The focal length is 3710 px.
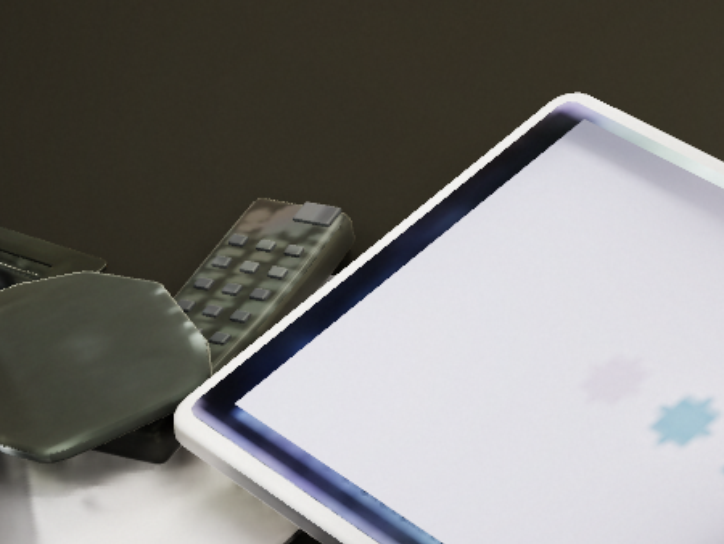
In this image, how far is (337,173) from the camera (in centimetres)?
148.2

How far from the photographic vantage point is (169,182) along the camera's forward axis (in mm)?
1499

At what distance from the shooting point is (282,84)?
1549 mm

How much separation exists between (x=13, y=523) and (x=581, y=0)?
0.39 metres

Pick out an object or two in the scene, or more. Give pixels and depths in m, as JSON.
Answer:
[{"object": "grey pouch", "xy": [65, 375], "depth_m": 1.352}]

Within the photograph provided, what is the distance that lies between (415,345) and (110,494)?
13.0 cm

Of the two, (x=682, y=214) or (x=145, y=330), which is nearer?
(x=682, y=214)

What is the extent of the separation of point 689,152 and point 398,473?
0.546 ft

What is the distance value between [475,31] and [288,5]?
3.66 inches

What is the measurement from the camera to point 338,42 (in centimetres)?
157.1

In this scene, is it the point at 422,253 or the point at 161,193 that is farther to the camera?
the point at 161,193

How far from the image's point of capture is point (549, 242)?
128.6 centimetres

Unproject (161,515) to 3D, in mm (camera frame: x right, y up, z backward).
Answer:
(-70, -86, -1304)

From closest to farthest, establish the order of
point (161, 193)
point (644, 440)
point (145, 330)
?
point (644, 440) < point (145, 330) < point (161, 193)

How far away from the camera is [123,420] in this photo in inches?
51.40

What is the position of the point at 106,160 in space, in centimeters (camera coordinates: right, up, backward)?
(-10.4, 4.6, -152.2)

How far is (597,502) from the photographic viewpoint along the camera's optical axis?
3.863ft

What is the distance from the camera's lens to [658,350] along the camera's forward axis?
48.11 inches
